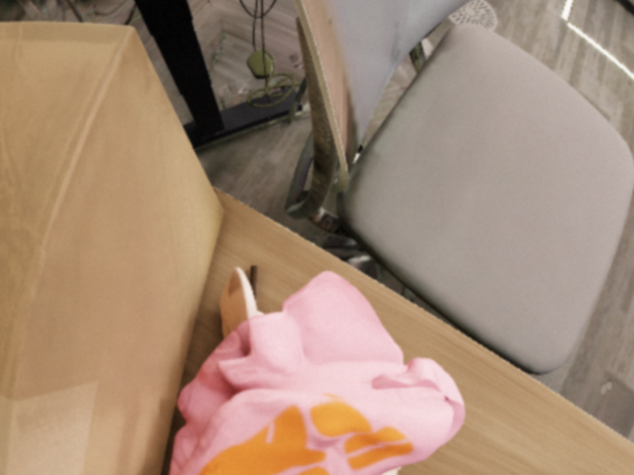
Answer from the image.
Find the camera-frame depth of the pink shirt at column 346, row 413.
About 21.9 centimeters.

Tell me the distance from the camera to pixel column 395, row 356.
About 28.6 centimeters.

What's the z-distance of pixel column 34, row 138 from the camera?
About 12.1 centimeters.

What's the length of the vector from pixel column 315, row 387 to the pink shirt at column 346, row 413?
About 3.1 centimeters.

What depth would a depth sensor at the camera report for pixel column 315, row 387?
About 24.3 centimeters.

